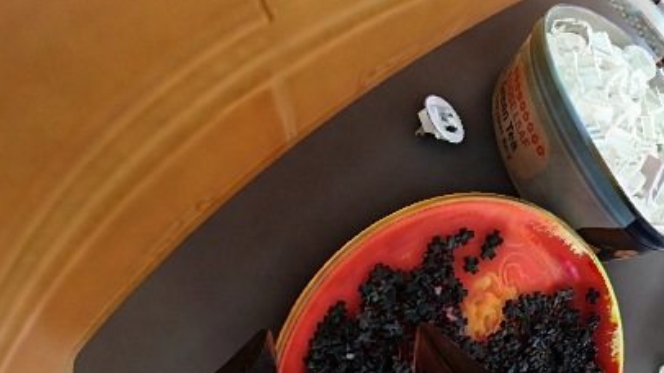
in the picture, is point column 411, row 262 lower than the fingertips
No.
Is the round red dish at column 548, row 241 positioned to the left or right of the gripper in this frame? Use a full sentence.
In this image, the round red dish at column 548, row 241 sits on the gripper's right.
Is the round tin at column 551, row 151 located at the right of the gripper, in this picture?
yes
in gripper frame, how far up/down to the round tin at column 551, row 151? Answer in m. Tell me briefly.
Shift 0.052 m up.
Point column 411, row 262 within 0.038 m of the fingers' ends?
no
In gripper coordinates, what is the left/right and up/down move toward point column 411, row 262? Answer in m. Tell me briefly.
Move 0.040 m right and 0.014 m down.
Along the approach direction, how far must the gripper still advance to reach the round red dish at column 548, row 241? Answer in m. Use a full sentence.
The forward distance from the fingertips along the tool axis to the round red dish at column 548, row 241 is 0.069 m.
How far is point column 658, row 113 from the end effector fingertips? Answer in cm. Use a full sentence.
Point column 658, row 113 is located 28.1 cm from the end effector's fingertips.
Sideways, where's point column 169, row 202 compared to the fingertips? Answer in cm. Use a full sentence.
The left-right offset of point column 169, row 202 with respect to the end effector is 8.6 cm left.
